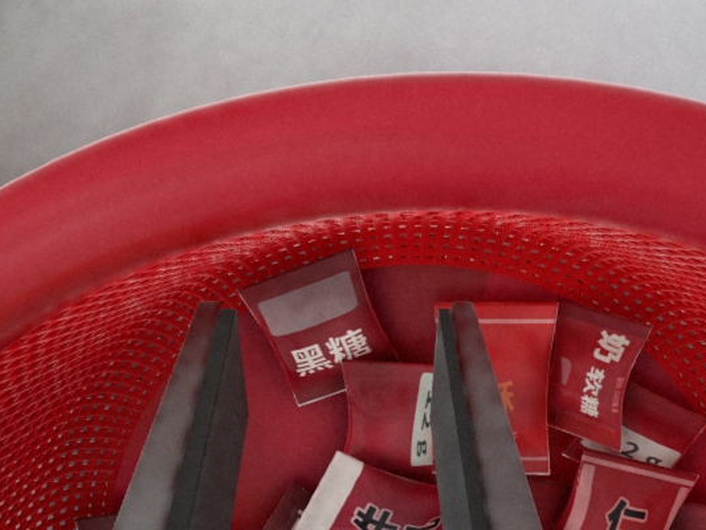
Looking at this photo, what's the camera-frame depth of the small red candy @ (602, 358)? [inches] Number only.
9.2
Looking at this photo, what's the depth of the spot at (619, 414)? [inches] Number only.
9.3
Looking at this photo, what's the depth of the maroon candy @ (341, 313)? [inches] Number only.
9.2
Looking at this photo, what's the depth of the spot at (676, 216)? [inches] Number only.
4.7
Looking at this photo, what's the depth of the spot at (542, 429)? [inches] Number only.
9.7
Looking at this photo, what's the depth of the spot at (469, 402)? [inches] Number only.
4.5
